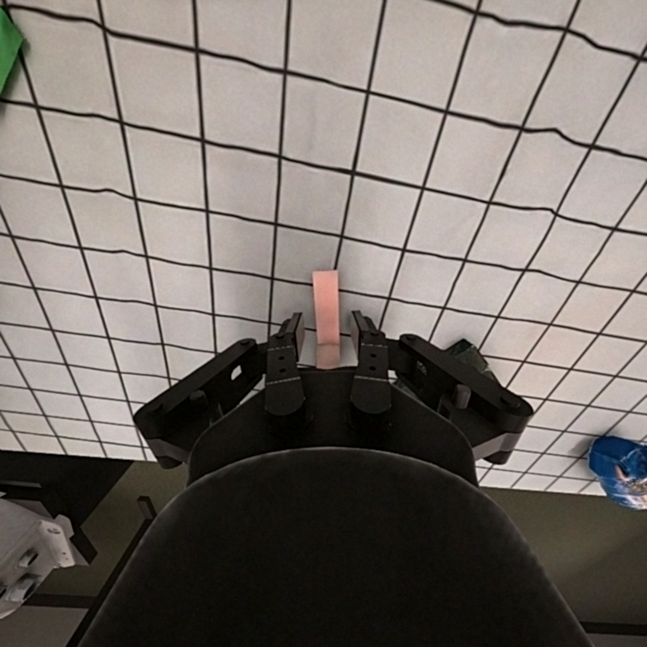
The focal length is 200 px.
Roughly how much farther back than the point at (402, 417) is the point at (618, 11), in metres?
about 0.03 m
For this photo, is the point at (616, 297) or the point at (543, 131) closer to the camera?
the point at (543, 131)
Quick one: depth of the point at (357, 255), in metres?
about 0.15 m
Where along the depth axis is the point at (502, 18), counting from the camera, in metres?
about 0.10 m
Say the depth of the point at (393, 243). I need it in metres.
about 0.14 m
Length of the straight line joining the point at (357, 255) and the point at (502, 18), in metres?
about 0.13 m
